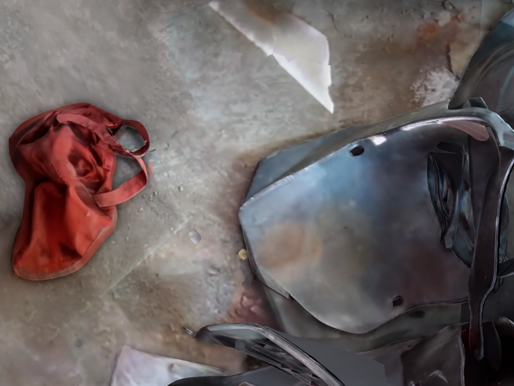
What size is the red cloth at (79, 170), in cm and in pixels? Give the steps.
Physical size ≈ 24.4 cm
Opposite edges: (78, 103), (81, 267)
Size in pixels = √((81 − 78)² + (267 − 103)²) = 164 px
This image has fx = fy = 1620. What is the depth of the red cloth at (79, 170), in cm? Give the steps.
Distance = focal length × physical size / size in pixels = 1620 × 24.4 / 164 = 241.0 cm
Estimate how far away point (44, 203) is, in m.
2.34
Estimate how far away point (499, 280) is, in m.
2.27
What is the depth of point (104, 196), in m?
2.38
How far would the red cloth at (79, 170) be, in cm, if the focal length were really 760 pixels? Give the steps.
Distance = focal length × physical size / size in pixels = 760 × 24.4 / 164 = 113.1 cm
